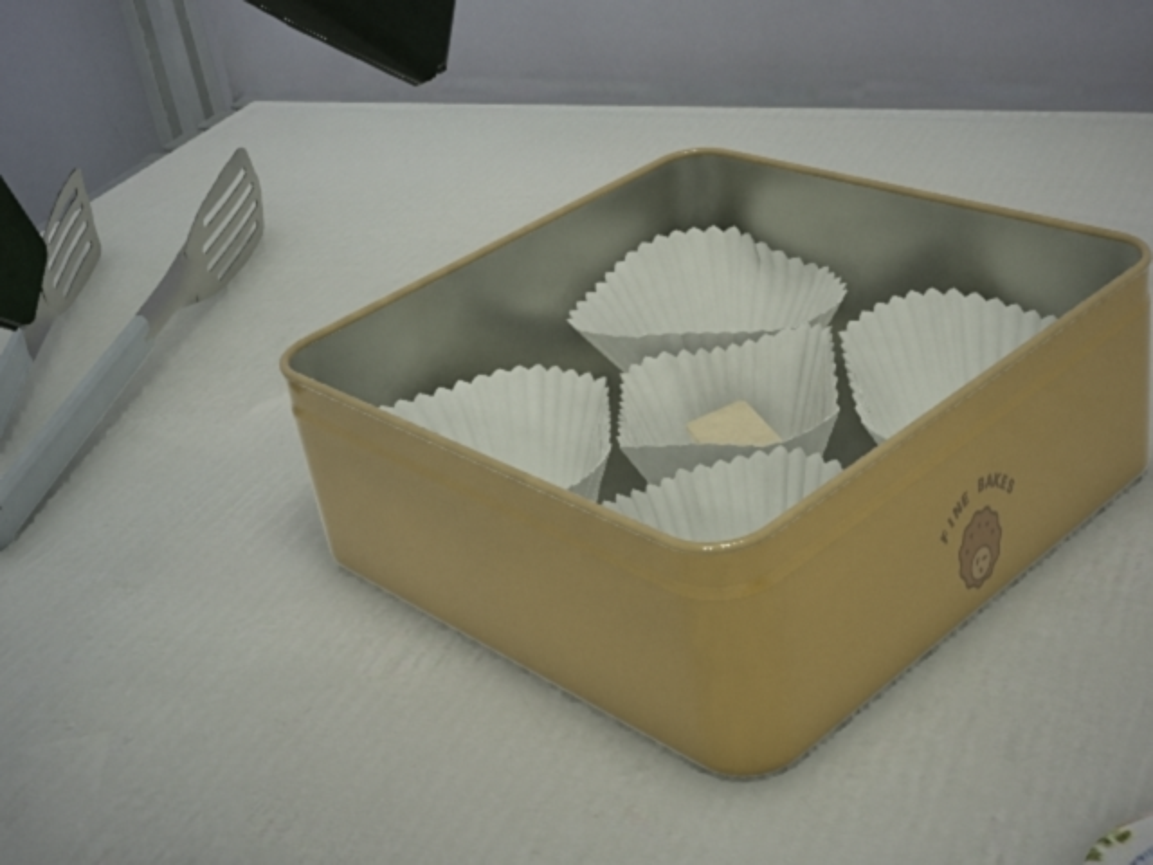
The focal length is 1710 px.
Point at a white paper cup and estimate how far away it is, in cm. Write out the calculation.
Position in the image: (705, 303)
Edges: (567, 320), (816, 265)
Size in pixels = √((816 - 567)² + (320 - 265)²) = 255 px
Actual size ≈ 8.3 cm
Depth = focal length · actual size / size in pixels = 1710 · 8.3 / 255 = 55.7 cm
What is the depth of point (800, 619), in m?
0.374
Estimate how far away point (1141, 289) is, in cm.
43.8
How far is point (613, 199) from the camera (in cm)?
54.3
